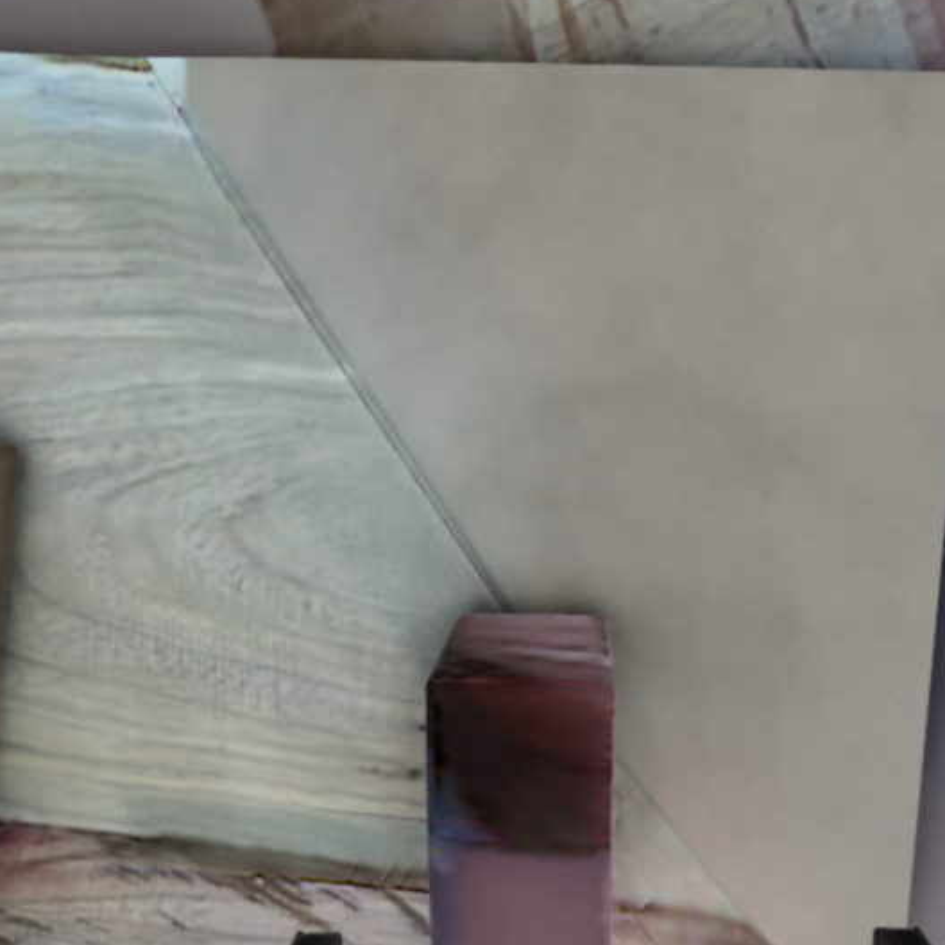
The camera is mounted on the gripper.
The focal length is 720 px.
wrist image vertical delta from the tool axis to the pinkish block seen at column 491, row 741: Up 0.012 metres
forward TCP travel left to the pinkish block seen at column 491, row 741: 0.042 metres
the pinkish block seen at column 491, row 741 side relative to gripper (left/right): Left
